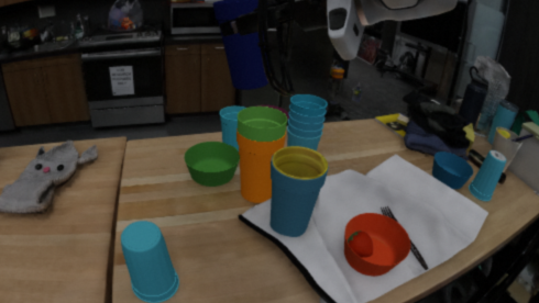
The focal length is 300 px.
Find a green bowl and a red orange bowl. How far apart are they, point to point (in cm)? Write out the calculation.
Green bowl: pixel (222, 159), depth: about 69.4 cm
Red orange bowl: pixel (383, 239), depth: about 48.0 cm
Difference across the image: about 33.1 cm
Depth difference = 69.4 - 48.0 = 21.4 cm
Distance = sqrt(difference across the image^2 + depth difference^2) = sqrt(33.1^2 + 21.4^2) = 39.4 cm
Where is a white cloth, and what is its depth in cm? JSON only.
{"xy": [409, 198], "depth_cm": 56.1}
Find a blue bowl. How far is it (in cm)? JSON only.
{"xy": [459, 168], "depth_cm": 65.6}
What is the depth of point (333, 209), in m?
0.565
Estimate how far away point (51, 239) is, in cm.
45.3
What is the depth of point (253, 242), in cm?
49.4
